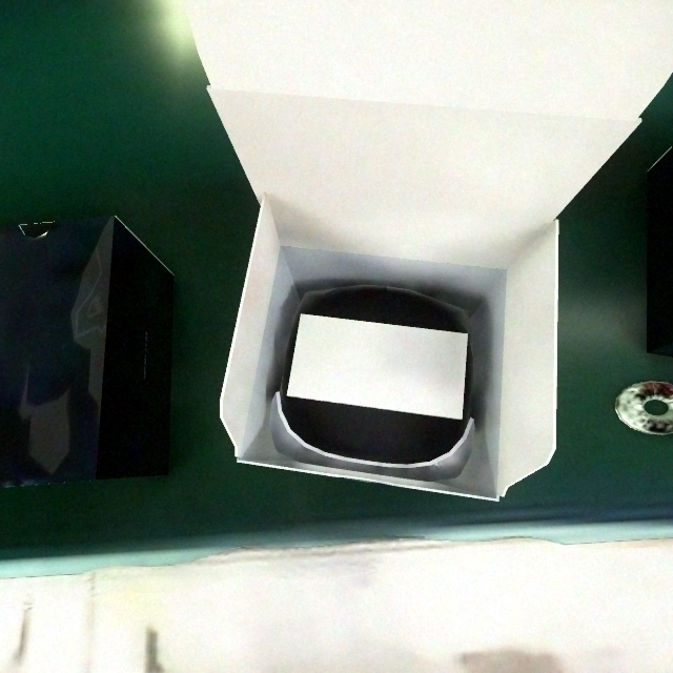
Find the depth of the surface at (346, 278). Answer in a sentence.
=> Its depth is about 6.3 inches.
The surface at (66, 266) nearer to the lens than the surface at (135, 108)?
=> Yes.
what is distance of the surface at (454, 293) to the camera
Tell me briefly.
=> 6.3 inches.
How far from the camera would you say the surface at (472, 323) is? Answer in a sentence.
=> It's about 6.9 inches away.
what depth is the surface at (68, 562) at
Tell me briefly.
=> Maybe 9.0 inches.
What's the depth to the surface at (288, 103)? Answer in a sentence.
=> The depth is 3.1 inches.
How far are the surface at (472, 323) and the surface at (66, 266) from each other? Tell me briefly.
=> Around 6.9 inches, point to point.
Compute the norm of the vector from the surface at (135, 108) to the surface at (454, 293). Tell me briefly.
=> 10.6 inches or so.
